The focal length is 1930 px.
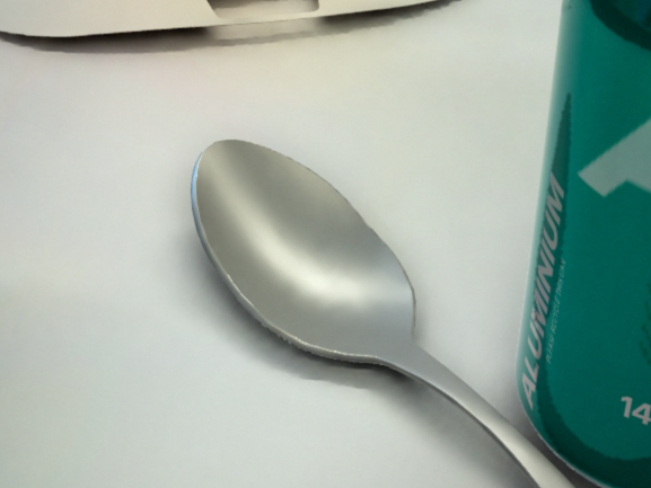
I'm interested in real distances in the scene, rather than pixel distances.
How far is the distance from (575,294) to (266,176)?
0.099 m

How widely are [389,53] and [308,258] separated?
8.6cm

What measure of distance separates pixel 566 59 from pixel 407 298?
9.2 centimetres

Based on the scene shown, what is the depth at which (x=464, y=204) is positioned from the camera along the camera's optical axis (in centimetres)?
42.9

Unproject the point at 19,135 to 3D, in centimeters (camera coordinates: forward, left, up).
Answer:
(44.3, 7.0, 2.5)

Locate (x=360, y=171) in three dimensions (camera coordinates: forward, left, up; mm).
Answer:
(437, -8, 16)

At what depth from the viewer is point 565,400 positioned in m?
0.349

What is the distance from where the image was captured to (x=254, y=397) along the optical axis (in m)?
0.380

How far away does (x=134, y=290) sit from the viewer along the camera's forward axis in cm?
40.3

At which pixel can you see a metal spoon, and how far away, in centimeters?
[346, 312], 39.7 centimeters

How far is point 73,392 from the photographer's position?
1.245 ft

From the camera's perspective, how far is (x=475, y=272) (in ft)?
1.350

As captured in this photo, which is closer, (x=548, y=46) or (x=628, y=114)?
(x=628, y=114)

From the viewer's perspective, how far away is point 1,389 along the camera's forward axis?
37.9 centimetres

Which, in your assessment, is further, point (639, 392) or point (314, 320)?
point (314, 320)

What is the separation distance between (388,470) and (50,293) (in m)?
0.084

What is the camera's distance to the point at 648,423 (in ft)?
1.109

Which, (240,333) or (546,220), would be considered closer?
(546,220)
